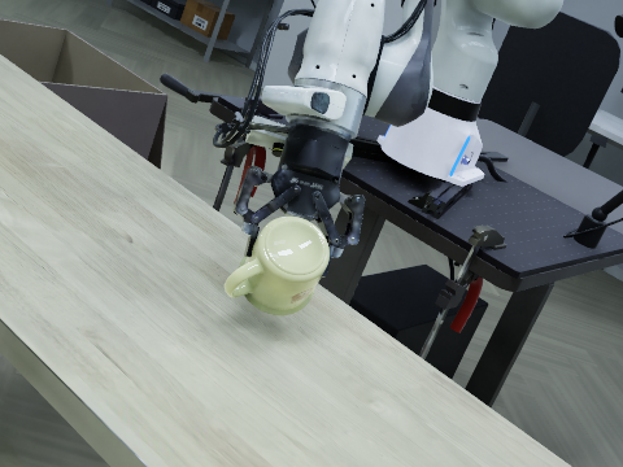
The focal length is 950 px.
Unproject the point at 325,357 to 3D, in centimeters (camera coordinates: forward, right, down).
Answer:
(112.7, 1.6, 14.8)

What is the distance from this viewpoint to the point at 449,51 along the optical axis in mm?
1574

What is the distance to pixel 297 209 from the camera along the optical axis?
3.612 feet

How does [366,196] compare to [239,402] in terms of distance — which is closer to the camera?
[239,402]

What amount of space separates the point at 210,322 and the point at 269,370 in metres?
0.10

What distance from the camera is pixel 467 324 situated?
253.4cm

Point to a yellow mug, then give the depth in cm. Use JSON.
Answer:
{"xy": [287, 247], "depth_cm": 107.1}

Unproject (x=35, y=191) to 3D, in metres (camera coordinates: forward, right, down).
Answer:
(1.248, -0.366, -0.056)

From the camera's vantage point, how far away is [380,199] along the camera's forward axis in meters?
1.54

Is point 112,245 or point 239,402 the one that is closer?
point 239,402

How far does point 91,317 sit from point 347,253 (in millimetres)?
725

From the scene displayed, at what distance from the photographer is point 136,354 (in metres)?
0.97

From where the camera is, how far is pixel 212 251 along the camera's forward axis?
1292 millimetres

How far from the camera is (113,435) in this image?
831 mm

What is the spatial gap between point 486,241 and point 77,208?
0.60m

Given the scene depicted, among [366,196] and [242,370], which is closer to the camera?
[242,370]

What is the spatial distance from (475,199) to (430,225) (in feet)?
0.88

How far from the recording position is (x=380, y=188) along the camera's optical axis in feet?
5.10
